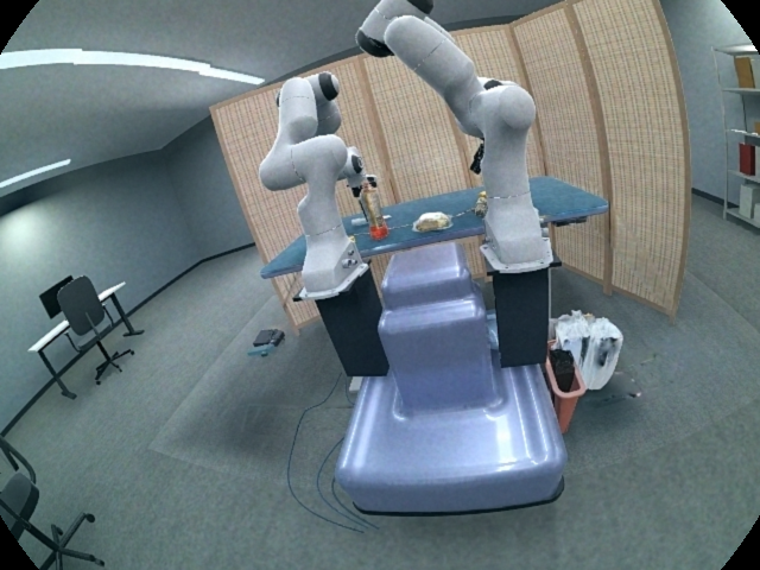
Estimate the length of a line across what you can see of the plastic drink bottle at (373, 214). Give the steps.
Real size ≈ 21.5 cm
Endpoints: (365, 180), (380, 238)
Apparent size = √((380 − 365)² + (238 − 180)²) = 60 px
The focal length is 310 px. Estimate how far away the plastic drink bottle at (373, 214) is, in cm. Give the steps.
Depth = focal length × real size ÷ apparent size = 310 × 21.5 ÷ 60 = 111.1 cm
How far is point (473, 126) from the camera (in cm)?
61.0
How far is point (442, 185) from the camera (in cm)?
183.4
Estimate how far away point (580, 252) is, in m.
1.662
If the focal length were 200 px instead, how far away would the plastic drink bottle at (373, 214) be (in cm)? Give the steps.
Depth = focal length × real size ÷ apparent size = 200 × 21.5 ÷ 60 = 71.7 cm
